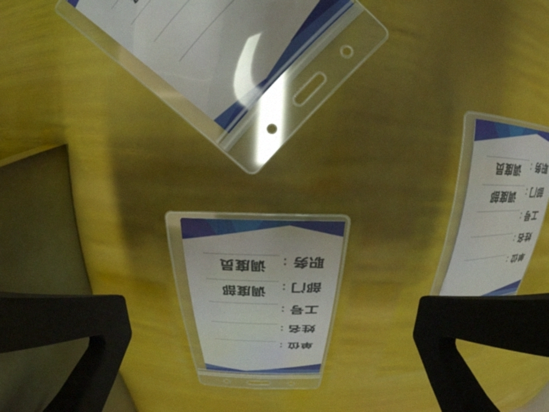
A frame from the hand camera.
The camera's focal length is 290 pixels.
Input: Does the spot at pixel x=190, y=13 or the spot at pixel x=165, y=355 sit farther from the camera?
Output: spot at pixel x=165, y=355
Input: Guess how far the white id card at x=266, y=309 is from the lens. In cm, please.
Output: 12.6
Input: How far into the scene is the spot at pixel x=253, y=331, counting from the camera? In cm, please.
Output: 13.2
Input: Quick one: depth of the spot at pixel x=361, y=119? In cm, please.
Output: 9.8
Input: Determine whether the spot at pixel x=351, y=127 is positioned farther from the camera than the spot at pixel x=360, y=394.
Output: no
Input: Say the depth of the spot at pixel x=162, y=399. In cm, please.
Output: 16.6
Input: Roughly how far is the white id card at x=266, y=309 from the spot at pixel x=165, y=355 in the actual scene? In cm, please.
Output: 7.5
